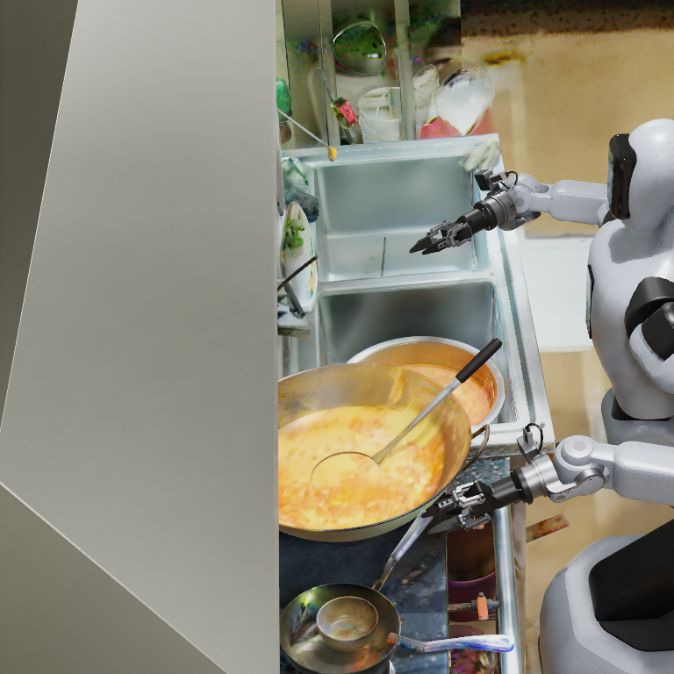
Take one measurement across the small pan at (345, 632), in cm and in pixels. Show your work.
True size ≈ 10.7 cm
Edges: (317, 624), (377, 624)
Size in pixels = 377 − 317 = 60 px
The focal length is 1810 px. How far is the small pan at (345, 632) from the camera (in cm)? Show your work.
Depth = focal length × true size ÷ size in pixels = 1810 × 10.7 ÷ 60 = 322.8 cm
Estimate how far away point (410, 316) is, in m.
4.273
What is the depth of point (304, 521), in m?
3.464
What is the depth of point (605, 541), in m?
4.204
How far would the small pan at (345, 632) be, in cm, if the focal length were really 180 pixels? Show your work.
Depth = focal length × true size ÷ size in pixels = 180 × 10.7 ÷ 60 = 32.1 cm
